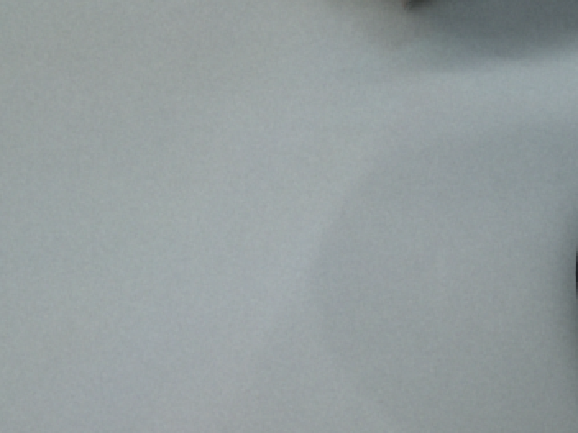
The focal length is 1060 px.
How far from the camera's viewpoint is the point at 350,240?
318 millimetres

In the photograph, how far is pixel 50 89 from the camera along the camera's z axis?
1.186 ft

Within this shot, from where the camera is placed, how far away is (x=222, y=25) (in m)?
0.373

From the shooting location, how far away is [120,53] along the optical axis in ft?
1.210

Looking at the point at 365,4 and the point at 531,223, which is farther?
the point at 365,4

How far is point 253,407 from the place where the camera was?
290 mm

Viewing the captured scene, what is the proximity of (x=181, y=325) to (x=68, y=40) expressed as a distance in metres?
0.124

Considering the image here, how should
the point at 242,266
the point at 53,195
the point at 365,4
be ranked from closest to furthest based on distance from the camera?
the point at 242,266 → the point at 53,195 → the point at 365,4

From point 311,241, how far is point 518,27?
11.3 centimetres

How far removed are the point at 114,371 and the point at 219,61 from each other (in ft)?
0.387

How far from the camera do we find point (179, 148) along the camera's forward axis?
34.3cm

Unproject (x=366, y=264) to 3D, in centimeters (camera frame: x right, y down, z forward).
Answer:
(2.3, 1.4, 31.2)

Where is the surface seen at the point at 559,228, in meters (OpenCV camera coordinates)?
(0.082, 0.004, 0.314)

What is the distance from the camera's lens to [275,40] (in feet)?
1.204

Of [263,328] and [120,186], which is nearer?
[263,328]

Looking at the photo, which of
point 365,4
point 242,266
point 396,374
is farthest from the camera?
point 365,4

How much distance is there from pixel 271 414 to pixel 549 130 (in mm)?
129

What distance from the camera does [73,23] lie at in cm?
37.9

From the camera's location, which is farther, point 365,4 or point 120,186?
point 365,4

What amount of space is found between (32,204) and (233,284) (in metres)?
0.071

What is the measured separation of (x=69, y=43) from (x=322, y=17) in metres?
0.088

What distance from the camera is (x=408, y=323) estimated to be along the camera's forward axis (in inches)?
11.81

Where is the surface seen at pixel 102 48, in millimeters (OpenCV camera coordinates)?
(-64, -58, 371)
